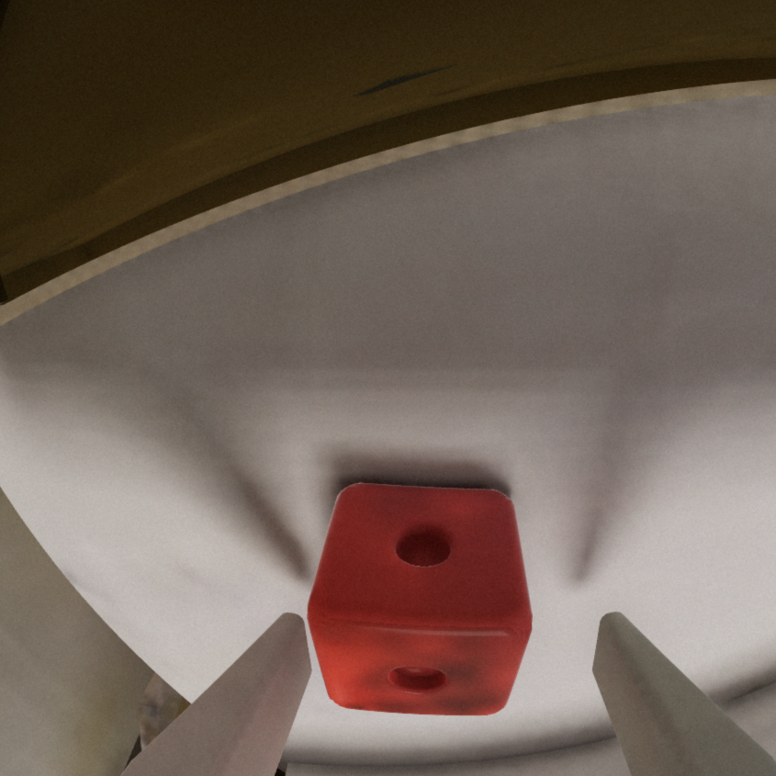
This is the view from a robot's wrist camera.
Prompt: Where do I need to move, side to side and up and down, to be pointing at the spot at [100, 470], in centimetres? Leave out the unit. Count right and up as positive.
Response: (-8.2, 3.1)

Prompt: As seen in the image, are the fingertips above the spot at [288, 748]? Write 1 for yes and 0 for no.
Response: 1

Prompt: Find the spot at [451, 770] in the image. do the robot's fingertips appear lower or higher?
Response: higher

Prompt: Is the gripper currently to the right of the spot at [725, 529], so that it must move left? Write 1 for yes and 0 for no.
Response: 0

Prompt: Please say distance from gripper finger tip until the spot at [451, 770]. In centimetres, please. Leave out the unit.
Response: 13.5

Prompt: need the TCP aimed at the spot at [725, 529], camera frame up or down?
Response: up

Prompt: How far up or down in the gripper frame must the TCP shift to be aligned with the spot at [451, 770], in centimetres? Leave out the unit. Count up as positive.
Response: -12.0

